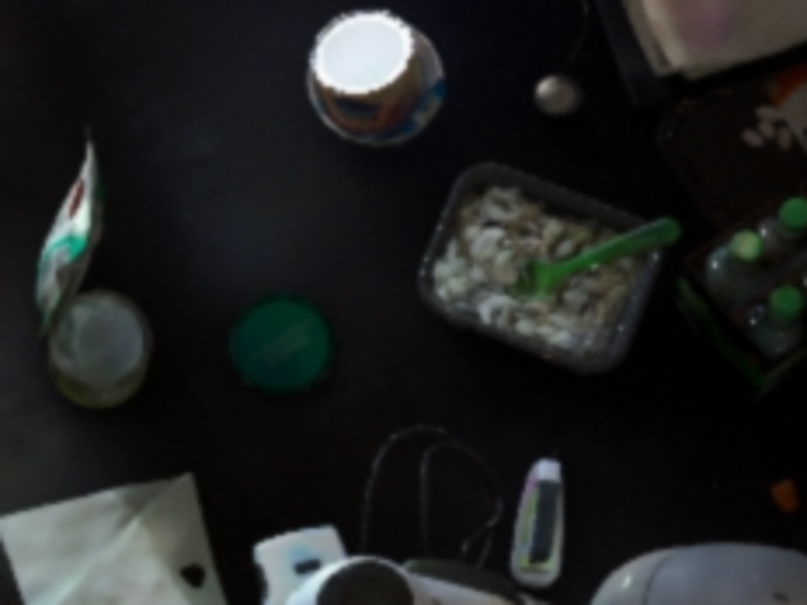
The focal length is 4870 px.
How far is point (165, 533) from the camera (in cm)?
407.6
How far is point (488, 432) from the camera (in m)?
4.10
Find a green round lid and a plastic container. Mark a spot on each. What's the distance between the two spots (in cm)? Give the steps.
Green round lid: at (293, 345), depth ≈ 411.9 cm
Plastic container: at (558, 199), depth ≈ 409.2 cm
Offset in the image plane ≈ 25.2 cm
Depth offset = 411.9 − 409.2 = 2.7 cm
Total distance = √(offset in the image plane² + depth offset²) = √(25.2² + 2.7²) = 25.3 cm
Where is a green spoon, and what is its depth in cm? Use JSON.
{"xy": [544, 272], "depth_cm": 410.0}
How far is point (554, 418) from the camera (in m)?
4.11
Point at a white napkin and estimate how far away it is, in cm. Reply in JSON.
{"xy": [116, 603], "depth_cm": 406.2}
